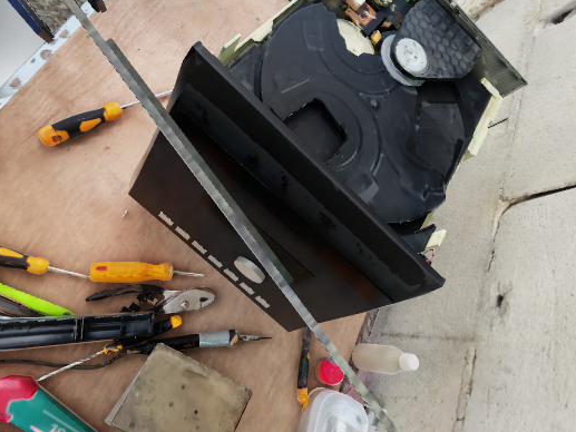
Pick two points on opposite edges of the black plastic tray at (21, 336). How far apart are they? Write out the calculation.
Real span ≈ 3.3 cm
Edges: (20, 317), (22, 349)
Span in the image = √((22 - 20)² + (349 - 317)²) = 32 px
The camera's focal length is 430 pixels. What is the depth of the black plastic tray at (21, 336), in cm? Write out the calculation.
Distance from the camera = focal length · real span / span in the image = 430 · 3.3 / 32 = 44.3 cm
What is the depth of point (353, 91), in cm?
42.1
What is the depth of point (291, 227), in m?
0.364
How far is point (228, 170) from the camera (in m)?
0.354
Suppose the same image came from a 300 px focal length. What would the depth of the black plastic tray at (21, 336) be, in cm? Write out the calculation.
Distance from the camera = focal length · real span / span in the image = 300 · 3.3 / 32 = 30.9 cm
